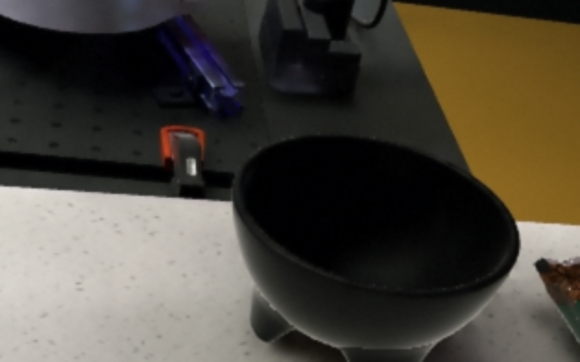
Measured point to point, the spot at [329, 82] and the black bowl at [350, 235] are 344 mm apart.
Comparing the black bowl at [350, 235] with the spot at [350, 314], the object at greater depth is the black bowl at [350, 235].
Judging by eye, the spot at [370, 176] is 517 mm from the camera.
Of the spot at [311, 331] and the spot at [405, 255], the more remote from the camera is the spot at [405, 255].
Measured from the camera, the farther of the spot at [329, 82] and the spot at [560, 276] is the spot at [329, 82].
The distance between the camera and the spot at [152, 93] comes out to 783 mm.
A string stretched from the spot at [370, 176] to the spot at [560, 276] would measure 102 mm.
